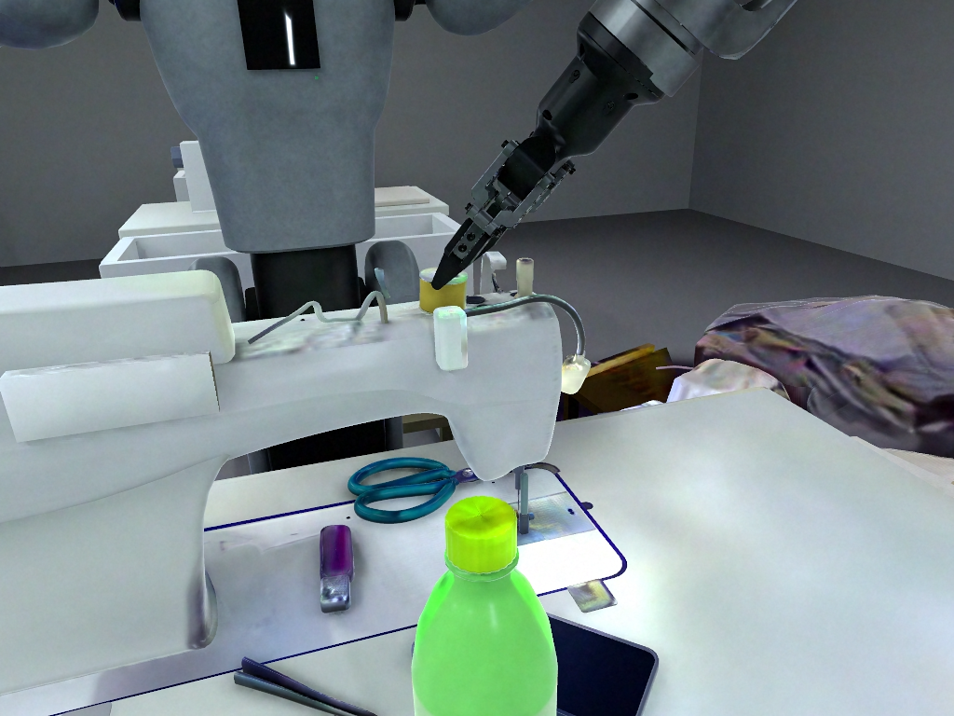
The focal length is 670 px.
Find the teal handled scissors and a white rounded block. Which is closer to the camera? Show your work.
Teal handled scissors: pixel (417, 482), depth ~ 70.1 cm
White rounded block: pixel (445, 346), depth ~ 48.3 cm
Comparison: 48.3 < 70.1
Closer to the camera: white rounded block
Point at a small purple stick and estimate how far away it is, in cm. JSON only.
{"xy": [333, 581], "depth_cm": 55.3}
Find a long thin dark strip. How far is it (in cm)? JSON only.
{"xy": [278, 681], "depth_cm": 46.8}
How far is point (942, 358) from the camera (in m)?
1.154
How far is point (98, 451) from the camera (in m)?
0.442
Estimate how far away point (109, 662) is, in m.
0.491
